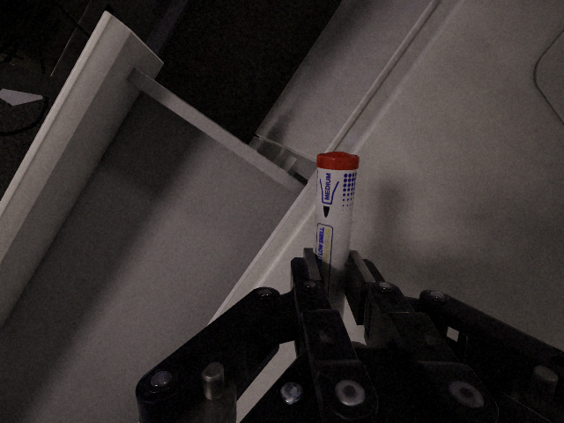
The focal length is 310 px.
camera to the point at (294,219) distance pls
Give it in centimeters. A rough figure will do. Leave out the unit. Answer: 25
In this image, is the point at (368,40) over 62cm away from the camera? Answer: No
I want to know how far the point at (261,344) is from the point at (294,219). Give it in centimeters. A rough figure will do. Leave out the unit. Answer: 15
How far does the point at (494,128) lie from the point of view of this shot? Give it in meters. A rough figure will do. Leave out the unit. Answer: 0.24
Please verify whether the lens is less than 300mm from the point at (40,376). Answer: No
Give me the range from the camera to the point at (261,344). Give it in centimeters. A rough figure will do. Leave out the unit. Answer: 12
